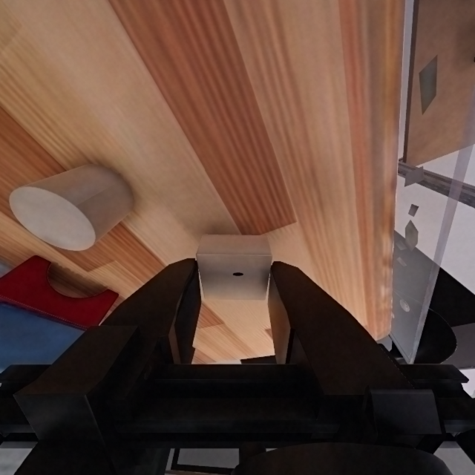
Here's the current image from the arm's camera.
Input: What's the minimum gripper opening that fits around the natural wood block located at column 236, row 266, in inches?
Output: 1.1 in wide.
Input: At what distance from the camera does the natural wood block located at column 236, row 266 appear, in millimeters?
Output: Roughly 69 mm from the viewpoint.
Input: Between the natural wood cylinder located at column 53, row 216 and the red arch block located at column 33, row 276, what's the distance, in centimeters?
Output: ~8.7 cm
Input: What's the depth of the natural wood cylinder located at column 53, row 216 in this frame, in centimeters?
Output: 6.2 cm or so.
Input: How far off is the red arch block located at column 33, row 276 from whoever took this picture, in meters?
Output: It's roughly 0.110 m from the lens.
